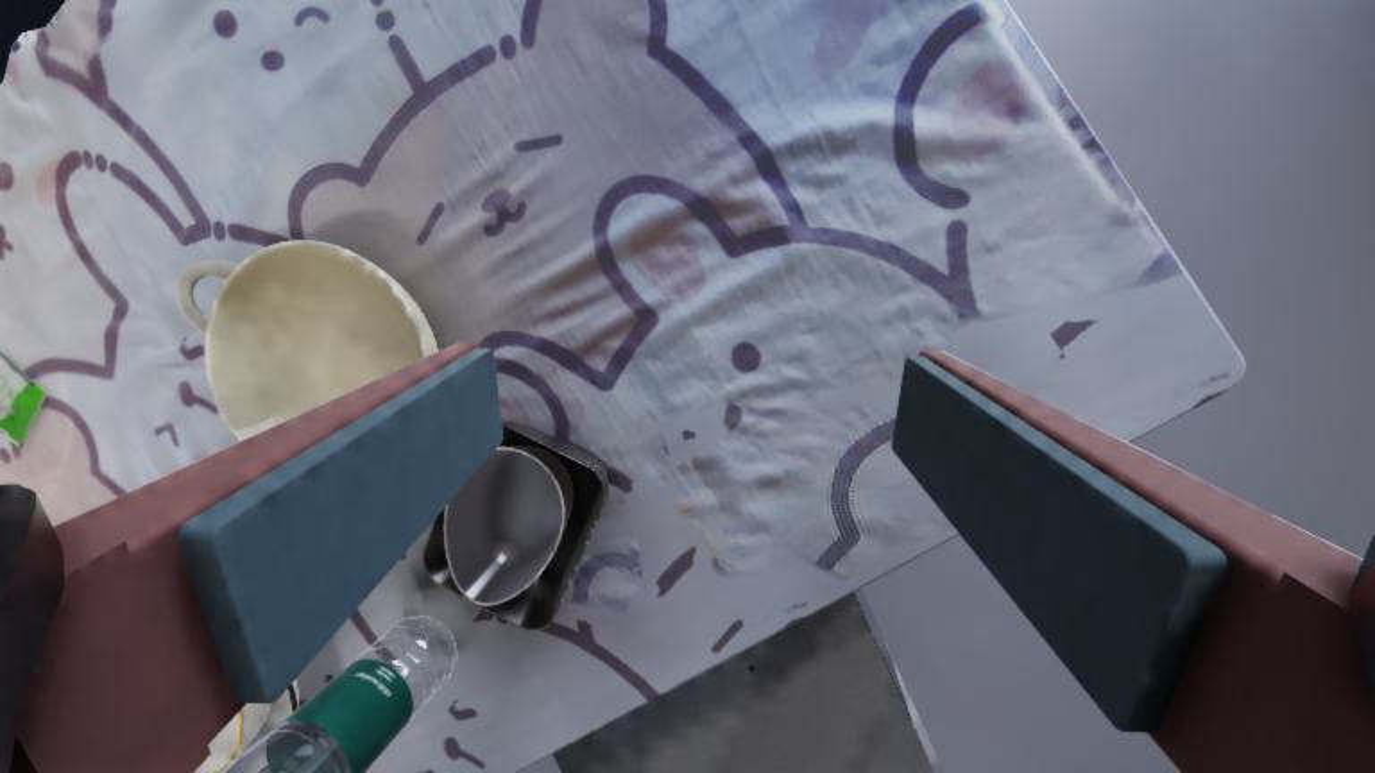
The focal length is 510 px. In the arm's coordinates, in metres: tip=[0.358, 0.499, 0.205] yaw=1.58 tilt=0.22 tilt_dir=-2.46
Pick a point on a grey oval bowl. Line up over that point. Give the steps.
Grey oval bowl: pixel (525, 532)
Where the gripper would land: (747, 329)
Offset right in the image ≈ -0.162 m
Offset up in the image ≈ -0.158 m
Image right, in the arm's axes = (cos(yaw), sin(yaw)) = (cos(1.58), sin(1.58)) = (-0.009, 1.000)
Image up, in the arm's axes = (-sin(yaw), cos(yaw)) = (-1.000, -0.009)
Move = offset right × image right + offset up × image up = -0.162 × (-0.009, 1.000) + (-0.158) × (-1.000, -0.009) = (0.159, -0.161) m
Target = tip + move = (0.358, 0.499) + (0.159, -0.161) = (0.517, 0.338) m
Length of the move = √(0.159² + (-0.161)²) = 0.226 m
Lined up before the move (within 0.02 m)? 0.226 ≥ 0.02, so no
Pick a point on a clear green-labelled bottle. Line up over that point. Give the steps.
Clear green-labelled bottle: pixel (319, 727)
Where the gripper would land: (747, 329)
Offset right in the image ≈ -0.247 m
Offset up in the image ≈ -0.244 m
Image right, in the arm's axes = (cos(yaw), sin(yaw)) = (cos(1.58), sin(1.58)) = (-0.009, 1.000)
Image up, in the arm's axes = (-sin(yaw), cos(yaw)) = (-1.000, -0.009)
Move = offset right × image right + offset up × image up = -0.247 × (-0.009, 1.000) + (-0.244) × (-1.000, -0.009) = (0.246, -0.245) m
Target = tip + move = (0.358, 0.499) + (0.246, -0.245) = (0.604, 0.254) m
Length of the move = √(0.246² + (-0.245)²) = 0.347 m
Lined up before the move (within 0.02 m)? 0.347 ≥ 0.02, so no
